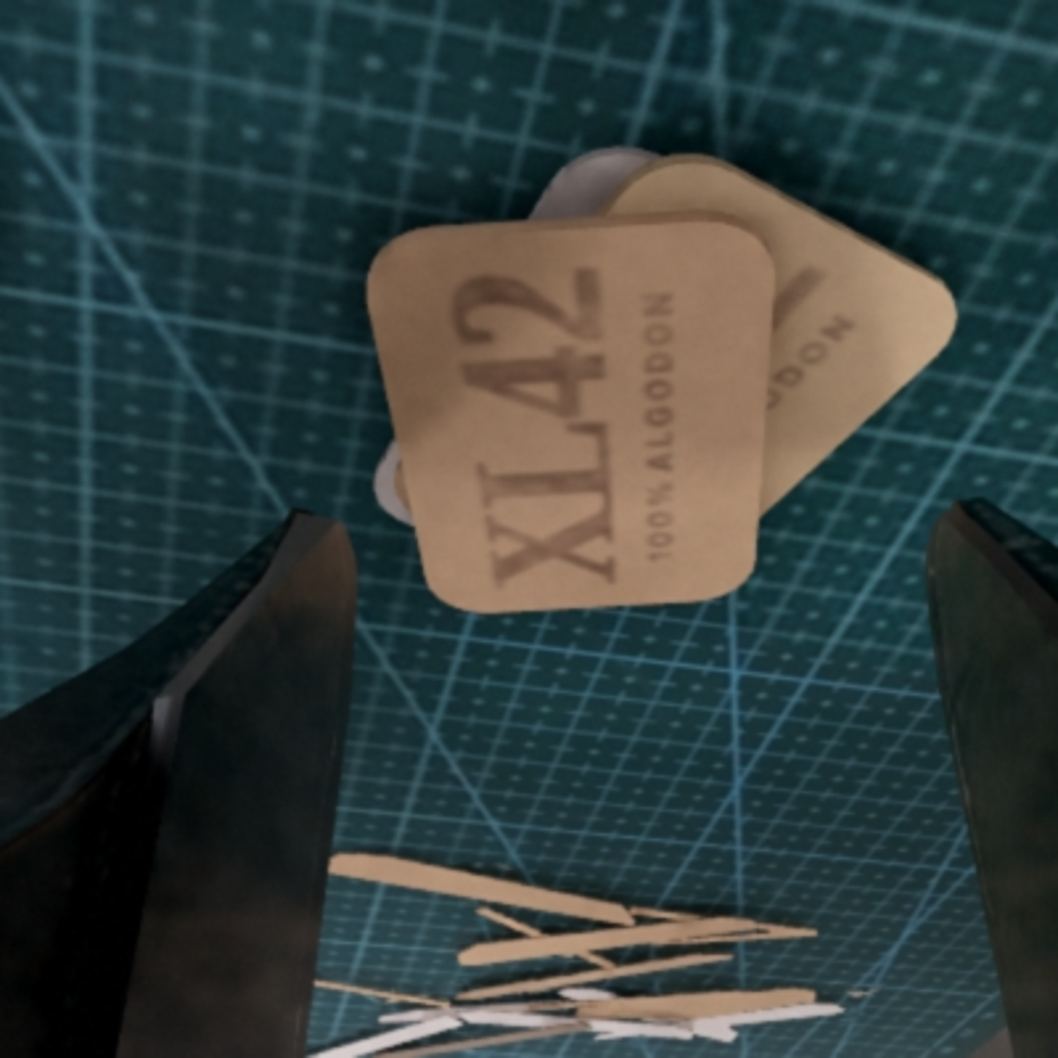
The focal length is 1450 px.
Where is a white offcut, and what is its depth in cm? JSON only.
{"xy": [741, 1017], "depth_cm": 29.7}
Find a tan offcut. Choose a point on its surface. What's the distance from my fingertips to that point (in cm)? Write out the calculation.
Where the fingertips would meet: pixel (629, 498), depth ≈ 14.3 cm
Tan offcut: pixel (757, 1003), depth ≈ 29.2 cm
Ahead = object depth - fingertip depth = 29.2 - 14.3 = 14.9 cm
Right of the fingertips ≈ 3.2 cm
Down from the fingertips ≈ 9.9 cm
Distance = √(ahead² + right² + down²) = √(14.9² + 3.2² + 9.9²) = 18.2 cm
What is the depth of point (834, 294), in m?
0.145
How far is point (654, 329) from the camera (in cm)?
14.6
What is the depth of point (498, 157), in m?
0.138
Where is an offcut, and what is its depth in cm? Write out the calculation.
Location: (554, 948)
Edges: (457, 956), (750, 920)
Apparent size = √((750 - 457)² + (956 - 920)²) = 295 px
Real size ≈ 5.5 cm
Distance = focal length · real size / apparent size = 1450 · 5.5 / 295 = 27.0 cm
